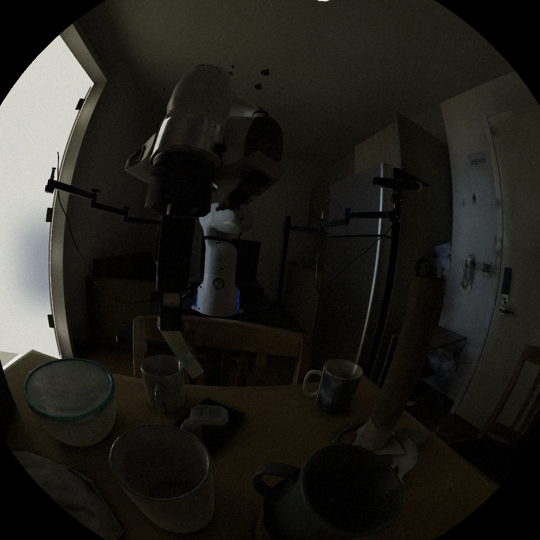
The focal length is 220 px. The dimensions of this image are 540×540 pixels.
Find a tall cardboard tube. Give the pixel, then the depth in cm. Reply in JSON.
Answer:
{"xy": [386, 410], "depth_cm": 22.0}

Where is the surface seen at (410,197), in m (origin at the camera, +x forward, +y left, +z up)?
(1.197, -0.940, 0.487)

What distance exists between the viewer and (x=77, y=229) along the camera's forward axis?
4.150 feet

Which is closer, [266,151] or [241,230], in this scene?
[266,151]

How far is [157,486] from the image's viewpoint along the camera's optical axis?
0.467ft

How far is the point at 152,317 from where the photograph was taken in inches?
18.69

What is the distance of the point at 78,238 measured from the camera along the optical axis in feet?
4.290

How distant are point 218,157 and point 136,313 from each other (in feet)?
5.956

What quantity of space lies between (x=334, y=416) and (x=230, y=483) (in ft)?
0.773

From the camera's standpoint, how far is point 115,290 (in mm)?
1523

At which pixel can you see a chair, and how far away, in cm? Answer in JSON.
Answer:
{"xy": [202, 331], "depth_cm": 50.1}

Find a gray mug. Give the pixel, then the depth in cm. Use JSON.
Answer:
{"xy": [345, 498], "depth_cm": 11.7}

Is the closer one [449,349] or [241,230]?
[241,230]

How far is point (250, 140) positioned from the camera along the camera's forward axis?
277mm

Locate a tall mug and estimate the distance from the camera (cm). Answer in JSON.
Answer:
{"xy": [145, 473], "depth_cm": 13.4}

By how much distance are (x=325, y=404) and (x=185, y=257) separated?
36.4cm

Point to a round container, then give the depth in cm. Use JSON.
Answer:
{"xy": [85, 428], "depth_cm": 15.1}

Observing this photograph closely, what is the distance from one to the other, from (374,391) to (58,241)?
6.611ft

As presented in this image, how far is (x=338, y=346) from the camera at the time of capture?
1.517 meters

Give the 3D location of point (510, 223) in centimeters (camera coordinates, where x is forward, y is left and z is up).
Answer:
(79.3, -163.3, 31.7)

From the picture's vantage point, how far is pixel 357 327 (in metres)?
1.330

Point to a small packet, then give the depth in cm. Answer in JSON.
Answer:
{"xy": [188, 355], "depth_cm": 19.9}
